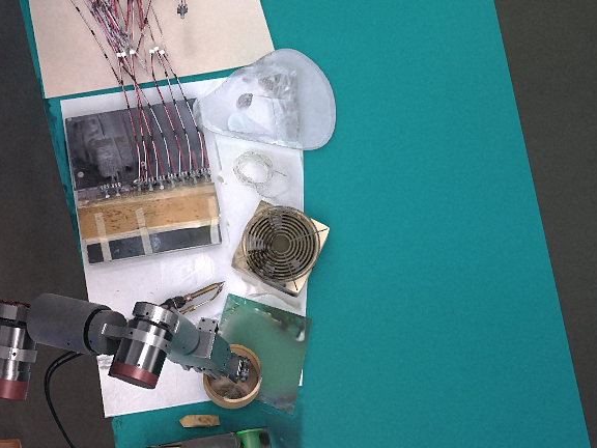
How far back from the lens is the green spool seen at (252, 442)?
The camera is 432 cm from the green spool seen at (252, 442).
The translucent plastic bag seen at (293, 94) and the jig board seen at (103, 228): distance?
36 cm or so.
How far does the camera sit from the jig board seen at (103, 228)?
About 448 cm from the camera.
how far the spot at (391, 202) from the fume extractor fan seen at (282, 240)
About 19 cm.
